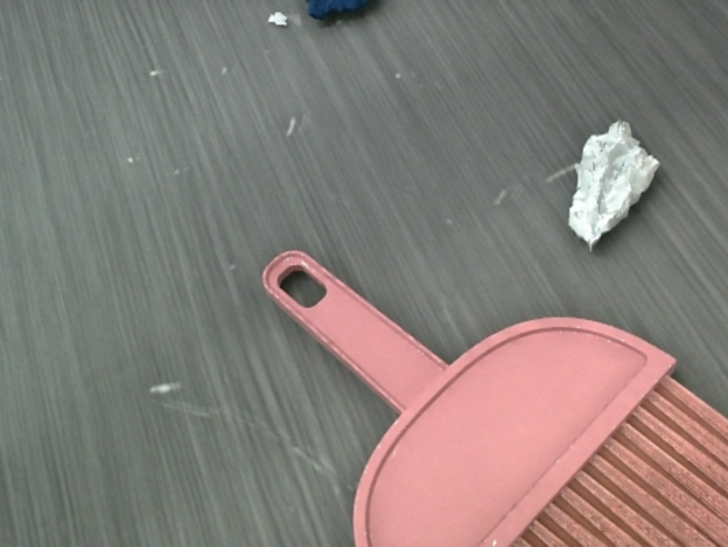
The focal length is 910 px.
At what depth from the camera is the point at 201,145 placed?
15.14 inches

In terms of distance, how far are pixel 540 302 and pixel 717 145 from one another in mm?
95

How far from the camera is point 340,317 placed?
0.323 m

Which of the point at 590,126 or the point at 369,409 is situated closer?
the point at 369,409

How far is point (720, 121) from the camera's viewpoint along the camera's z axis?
13.82 inches

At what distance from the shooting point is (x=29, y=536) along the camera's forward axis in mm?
305

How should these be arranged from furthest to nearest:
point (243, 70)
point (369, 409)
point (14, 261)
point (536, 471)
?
point (243, 70) → point (14, 261) → point (369, 409) → point (536, 471)

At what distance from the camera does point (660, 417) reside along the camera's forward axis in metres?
0.287

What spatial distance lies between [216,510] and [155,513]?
0.070 feet

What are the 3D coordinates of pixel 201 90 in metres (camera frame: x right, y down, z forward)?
(-0.072, -0.081, 0.401)

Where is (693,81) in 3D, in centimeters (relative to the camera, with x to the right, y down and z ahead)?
(13.0, -7.6, 36.3)

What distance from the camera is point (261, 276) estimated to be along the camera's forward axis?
34.6 centimetres

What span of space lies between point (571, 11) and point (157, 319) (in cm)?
21.7

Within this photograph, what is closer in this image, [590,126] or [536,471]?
[536,471]

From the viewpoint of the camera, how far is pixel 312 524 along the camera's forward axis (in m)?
0.293

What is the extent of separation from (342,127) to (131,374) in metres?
0.132

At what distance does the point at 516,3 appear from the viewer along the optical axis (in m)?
0.400
